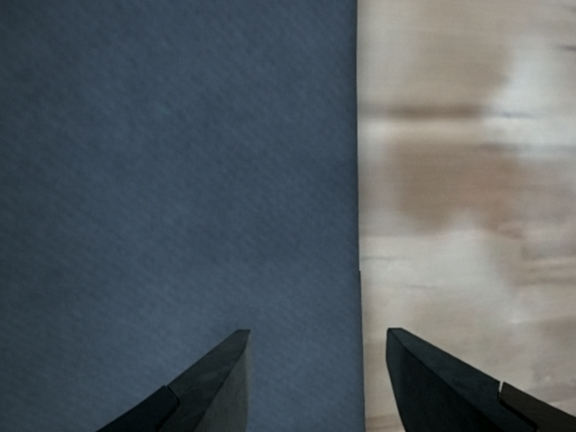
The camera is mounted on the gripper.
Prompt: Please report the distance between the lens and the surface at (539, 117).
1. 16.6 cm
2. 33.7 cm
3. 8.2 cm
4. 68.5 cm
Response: 1. 16.6 cm

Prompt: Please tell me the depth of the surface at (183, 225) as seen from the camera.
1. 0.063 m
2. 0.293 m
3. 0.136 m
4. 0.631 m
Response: 3. 0.136 m

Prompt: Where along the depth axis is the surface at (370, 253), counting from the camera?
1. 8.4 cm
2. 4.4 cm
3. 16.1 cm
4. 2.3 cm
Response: 3. 16.1 cm

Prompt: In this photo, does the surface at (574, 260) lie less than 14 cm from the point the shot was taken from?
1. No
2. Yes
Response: 1. No

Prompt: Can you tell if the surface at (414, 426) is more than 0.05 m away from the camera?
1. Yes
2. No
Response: 1. Yes

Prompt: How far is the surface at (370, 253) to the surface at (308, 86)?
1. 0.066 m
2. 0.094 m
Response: 1. 0.066 m

